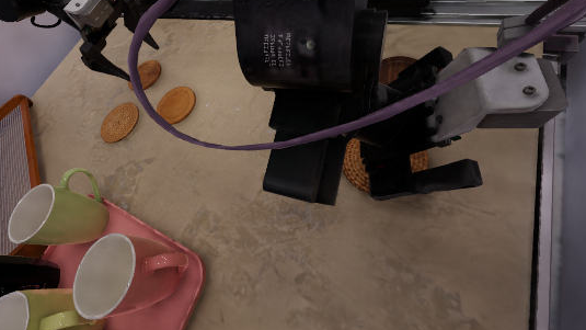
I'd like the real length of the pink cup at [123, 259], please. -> approx. 5.1 inches
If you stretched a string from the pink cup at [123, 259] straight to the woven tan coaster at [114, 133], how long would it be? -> approx. 11.6 inches
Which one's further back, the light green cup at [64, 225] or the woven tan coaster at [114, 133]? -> the woven tan coaster
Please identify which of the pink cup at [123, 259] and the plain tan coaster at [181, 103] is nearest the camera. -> the pink cup
